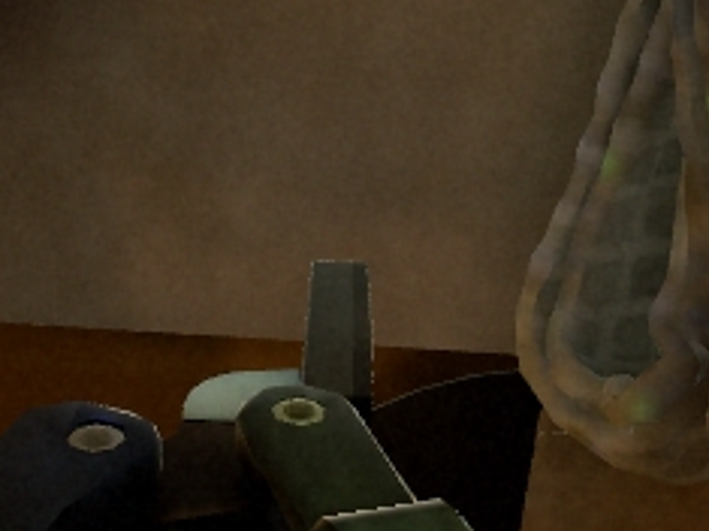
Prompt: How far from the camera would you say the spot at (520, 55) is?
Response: 23.5 centimeters

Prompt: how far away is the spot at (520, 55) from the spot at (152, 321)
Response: 8.6 centimeters

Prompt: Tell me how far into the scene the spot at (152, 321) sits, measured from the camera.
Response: 24.9 centimeters

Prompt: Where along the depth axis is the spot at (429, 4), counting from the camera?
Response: 22.8 centimeters

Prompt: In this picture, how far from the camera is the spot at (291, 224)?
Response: 24.4 centimeters

